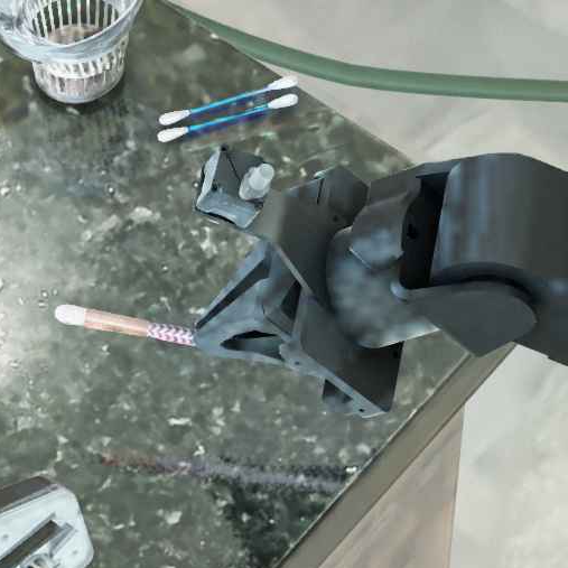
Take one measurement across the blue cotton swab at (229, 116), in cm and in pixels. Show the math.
Actual size ≈ 7.8 cm
Endpoints: (158, 137), (297, 97)
Apparent size = sqrt((297 - 158)^2 + (137 - 97)^2) = 145 px
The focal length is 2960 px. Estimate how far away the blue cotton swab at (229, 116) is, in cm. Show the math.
Distance = focal length * actual size / apparent size = 2960 * 7.8 / 145 = 159.2 cm
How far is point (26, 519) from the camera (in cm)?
132.5
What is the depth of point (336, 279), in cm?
133.3
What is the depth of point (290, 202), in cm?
132.9
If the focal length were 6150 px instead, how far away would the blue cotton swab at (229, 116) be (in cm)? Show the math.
Distance = focal length * actual size / apparent size = 6150 * 7.8 / 145 = 330.8 cm
